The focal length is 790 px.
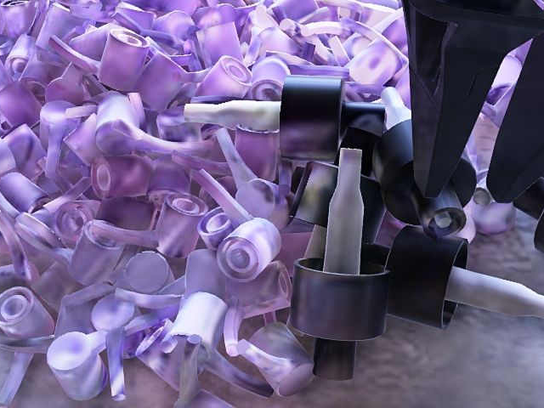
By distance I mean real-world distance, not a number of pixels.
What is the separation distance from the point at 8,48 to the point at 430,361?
0.237 meters

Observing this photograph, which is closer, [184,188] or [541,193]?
[541,193]

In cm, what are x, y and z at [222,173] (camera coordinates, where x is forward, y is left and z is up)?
(28.5, 1.8, 1.1)

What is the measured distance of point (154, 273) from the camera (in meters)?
0.273

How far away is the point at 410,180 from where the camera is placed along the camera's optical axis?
24.8 cm

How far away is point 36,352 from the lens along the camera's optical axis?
0.274 m

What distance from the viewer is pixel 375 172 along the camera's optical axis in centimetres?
26.2

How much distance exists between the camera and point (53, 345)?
0.857 ft

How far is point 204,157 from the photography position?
0.972ft

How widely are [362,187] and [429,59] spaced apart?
5.6cm

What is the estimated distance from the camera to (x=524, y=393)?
0.244 m

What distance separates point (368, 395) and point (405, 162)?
7.5 centimetres

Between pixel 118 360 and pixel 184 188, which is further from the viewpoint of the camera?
pixel 184 188

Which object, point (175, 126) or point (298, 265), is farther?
point (175, 126)

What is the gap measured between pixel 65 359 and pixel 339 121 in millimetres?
121

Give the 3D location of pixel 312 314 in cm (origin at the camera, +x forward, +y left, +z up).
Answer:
(23.8, -1.2, -3.3)

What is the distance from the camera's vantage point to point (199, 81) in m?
0.300
